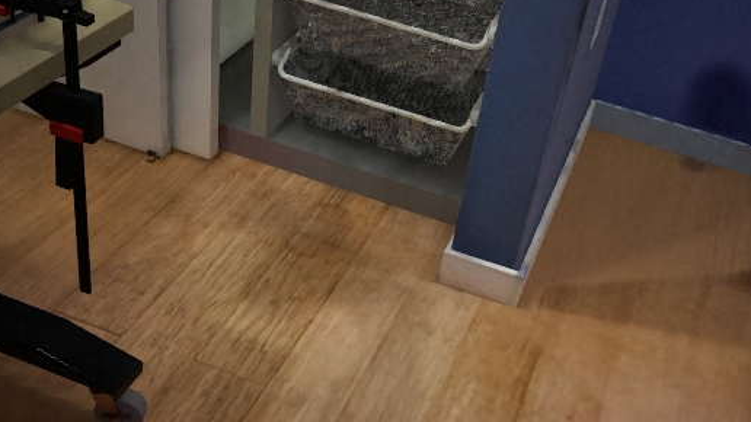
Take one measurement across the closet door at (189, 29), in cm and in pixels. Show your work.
True size: about 11.1 cm
Edge pixels: (167, 29), (219, 29)
Size in pixels = 219 - 167 = 52 px
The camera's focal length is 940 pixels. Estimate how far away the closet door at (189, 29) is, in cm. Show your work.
Depth = focal length * true size / size in pixels = 940 * 11.1 / 52 = 200.7 cm
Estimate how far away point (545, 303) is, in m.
1.874
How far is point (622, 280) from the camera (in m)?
1.973
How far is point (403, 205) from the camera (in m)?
2.049
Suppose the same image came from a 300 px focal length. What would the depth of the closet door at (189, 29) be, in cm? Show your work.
Depth = focal length * true size / size in pixels = 300 * 11.1 / 52 = 64.0 cm
